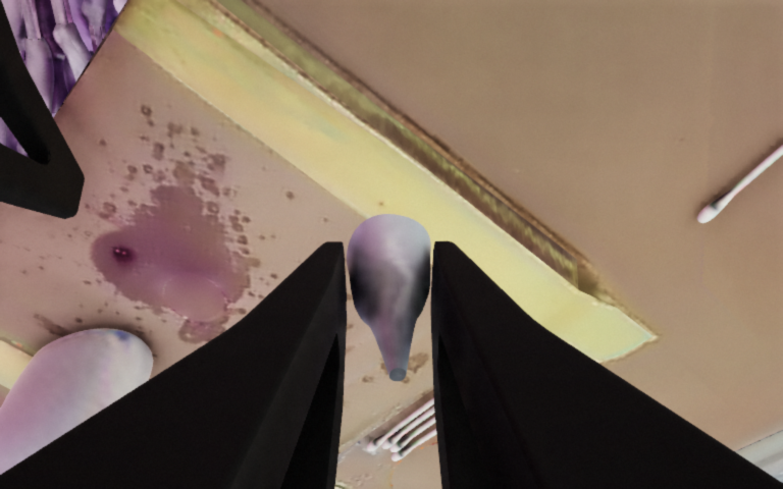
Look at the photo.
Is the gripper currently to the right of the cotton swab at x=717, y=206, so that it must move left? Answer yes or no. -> no
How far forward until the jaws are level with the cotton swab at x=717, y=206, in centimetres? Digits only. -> 8.4
